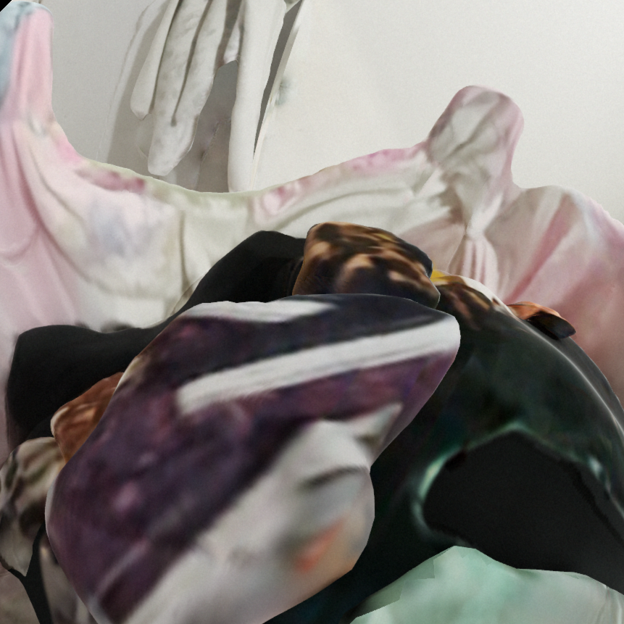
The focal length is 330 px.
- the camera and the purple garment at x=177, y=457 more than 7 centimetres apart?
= yes
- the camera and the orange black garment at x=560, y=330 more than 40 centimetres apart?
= no
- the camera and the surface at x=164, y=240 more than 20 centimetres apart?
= yes
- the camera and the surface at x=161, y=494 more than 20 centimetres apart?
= no
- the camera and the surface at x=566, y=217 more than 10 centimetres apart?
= yes
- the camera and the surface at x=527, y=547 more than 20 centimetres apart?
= no
